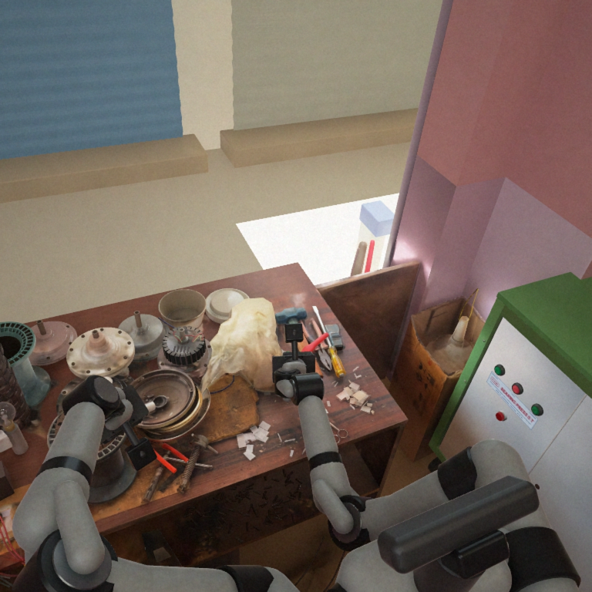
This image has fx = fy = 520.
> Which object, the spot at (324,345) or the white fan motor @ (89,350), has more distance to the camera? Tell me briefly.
The spot at (324,345), it's more distant.
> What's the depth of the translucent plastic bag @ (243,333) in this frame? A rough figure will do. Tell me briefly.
Roughly 141 centimeters from the viewpoint.
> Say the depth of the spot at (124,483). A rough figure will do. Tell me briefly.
Estimated at 119 centimeters.
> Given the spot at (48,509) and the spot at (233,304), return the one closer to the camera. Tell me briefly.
Going with the spot at (48,509).
